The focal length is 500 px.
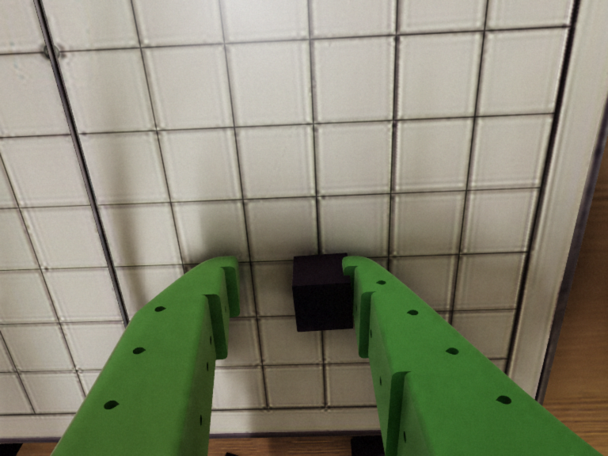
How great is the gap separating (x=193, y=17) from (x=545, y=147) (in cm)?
6.4

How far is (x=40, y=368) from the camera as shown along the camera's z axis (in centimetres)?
11.6

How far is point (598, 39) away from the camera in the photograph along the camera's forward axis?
0.081 m

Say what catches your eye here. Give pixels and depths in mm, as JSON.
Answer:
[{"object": "black cube", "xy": [313, 289], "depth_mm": 91}]

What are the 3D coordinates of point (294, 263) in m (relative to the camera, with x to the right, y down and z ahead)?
(-0.002, 0.007, 0.098)

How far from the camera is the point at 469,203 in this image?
0.310ft

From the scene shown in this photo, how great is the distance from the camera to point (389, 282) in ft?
0.279

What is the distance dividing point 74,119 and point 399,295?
6.4 cm

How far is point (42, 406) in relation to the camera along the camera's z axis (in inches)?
4.80

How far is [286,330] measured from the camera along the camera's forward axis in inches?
4.32

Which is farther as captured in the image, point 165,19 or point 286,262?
point 286,262

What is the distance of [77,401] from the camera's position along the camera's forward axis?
0.121 m

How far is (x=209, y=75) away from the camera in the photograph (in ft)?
0.276

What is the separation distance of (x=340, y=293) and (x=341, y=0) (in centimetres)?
4.9

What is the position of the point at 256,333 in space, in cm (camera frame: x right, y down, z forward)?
(-1.0, 2.3, 11.0)

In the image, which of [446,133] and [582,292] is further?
[582,292]

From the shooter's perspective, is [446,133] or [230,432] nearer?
[446,133]

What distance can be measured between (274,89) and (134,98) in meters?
0.024
